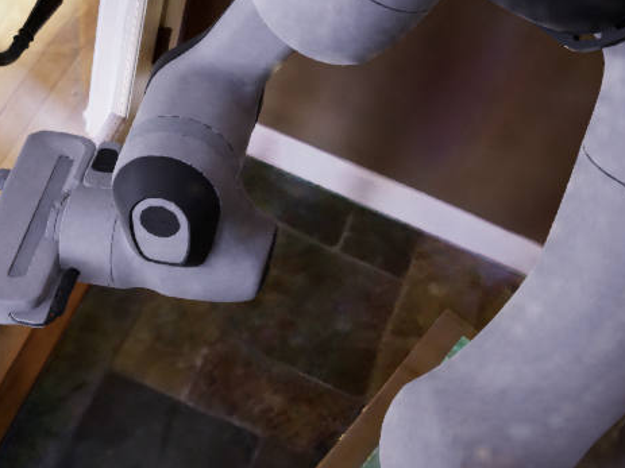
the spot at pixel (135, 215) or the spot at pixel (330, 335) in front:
the spot at pixel (135, 215)
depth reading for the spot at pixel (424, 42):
1.78m
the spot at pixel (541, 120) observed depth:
1.84m
